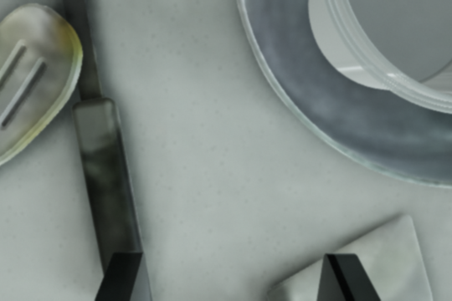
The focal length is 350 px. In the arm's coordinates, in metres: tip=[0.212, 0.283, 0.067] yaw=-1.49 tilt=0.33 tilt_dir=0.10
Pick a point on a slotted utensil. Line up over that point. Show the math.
Slotted utensil: at (21, 76)
Where the gripper would land: (226, 183)
Gap right in the picture ≈ -0.108 m
Gap up in the picture ≈ 0.061 m
Picture right, in the arm's axes = (cos(yaw), sin(yaw)) = (cos(-1.49), sin(-1.49)) = (0.081, -0.997)
Picture up, in the arm's axes = (-sin(yaw), cos(yaw)) = (0.997, 0.081)
Move = gap right × picture right + gap up × picture up = -0.108 × (0.081, -0.997) + 0.061 × (0.997, 0.081) = (0.052, 0.113) m
Target = tip + move = (0.212, 0.283) + (0.052, 0.113) = (0.264, 0.396) m
Distance to move = √(0.052² + 0.113²) = 0.124 m
Already lined up (within 0.02 m)? 0.124 ≥ 0.02, so no
